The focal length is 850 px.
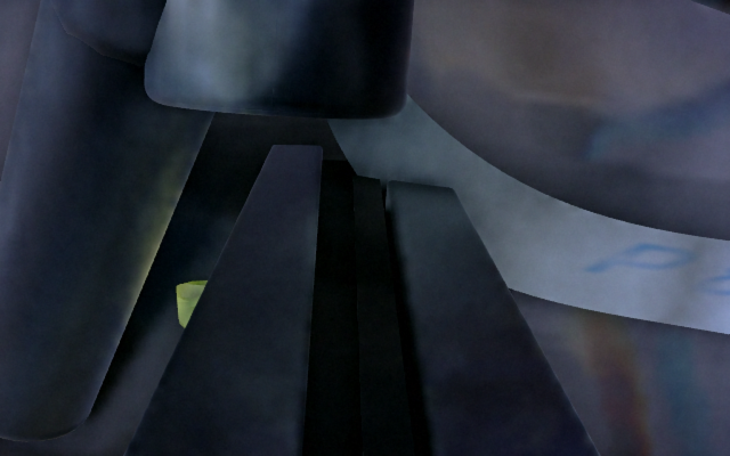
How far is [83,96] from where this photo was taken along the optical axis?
47 mm

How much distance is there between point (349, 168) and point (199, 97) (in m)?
0.027

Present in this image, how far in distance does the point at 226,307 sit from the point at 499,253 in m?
0.029

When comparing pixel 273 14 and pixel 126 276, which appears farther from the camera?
pixel 126 276

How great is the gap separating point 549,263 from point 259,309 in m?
0.031

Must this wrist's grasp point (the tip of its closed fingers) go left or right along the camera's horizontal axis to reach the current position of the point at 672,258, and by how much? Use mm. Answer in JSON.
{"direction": "right", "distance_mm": 26}

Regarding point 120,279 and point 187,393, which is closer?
point 187,393

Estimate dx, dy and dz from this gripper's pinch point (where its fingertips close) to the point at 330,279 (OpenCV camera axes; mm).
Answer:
(-1, -2, -25)

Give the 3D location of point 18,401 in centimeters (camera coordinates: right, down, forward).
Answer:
(-2.8, 1.4, 6.8)

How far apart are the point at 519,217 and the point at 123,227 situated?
0.092 feet

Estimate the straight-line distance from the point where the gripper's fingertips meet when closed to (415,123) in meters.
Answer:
0.021

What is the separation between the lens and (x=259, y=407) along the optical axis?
1.39 inches

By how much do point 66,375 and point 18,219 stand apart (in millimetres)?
17

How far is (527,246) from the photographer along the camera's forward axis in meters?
0.065

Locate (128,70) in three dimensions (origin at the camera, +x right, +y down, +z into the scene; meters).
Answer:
(-0.013, -0.008, 0.045)

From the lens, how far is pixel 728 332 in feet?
0.254

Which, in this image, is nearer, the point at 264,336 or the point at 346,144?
the point at 264,336

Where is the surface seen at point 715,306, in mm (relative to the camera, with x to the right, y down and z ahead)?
(31, 7, 74)

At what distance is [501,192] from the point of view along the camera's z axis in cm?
6.0

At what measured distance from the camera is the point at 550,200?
0.061 m

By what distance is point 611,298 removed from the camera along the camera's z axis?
0.235 feet

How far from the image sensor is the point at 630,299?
0.072m

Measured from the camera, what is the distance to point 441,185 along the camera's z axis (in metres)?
0.061
